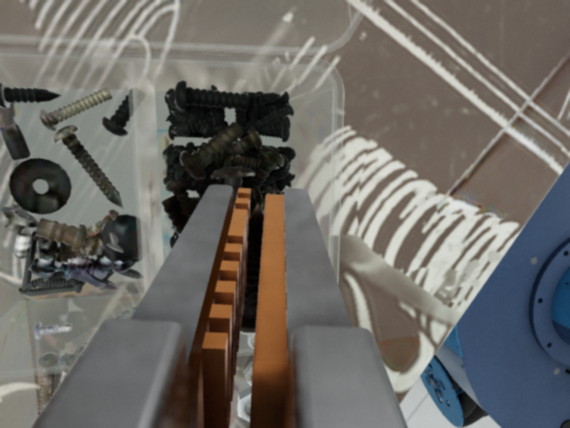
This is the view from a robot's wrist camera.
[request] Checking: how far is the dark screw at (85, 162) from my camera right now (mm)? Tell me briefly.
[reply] Looks like 109mm.
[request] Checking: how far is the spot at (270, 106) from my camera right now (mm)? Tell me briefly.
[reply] Looks like 110mm.
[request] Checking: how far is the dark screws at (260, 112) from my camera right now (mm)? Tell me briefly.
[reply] Looks like 109mm.
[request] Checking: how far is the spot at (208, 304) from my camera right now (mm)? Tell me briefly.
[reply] Looks like 47mm.
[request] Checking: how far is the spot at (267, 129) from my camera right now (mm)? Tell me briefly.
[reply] Looks like 109mm.
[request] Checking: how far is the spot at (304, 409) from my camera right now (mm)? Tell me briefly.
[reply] Looks like 26mm.
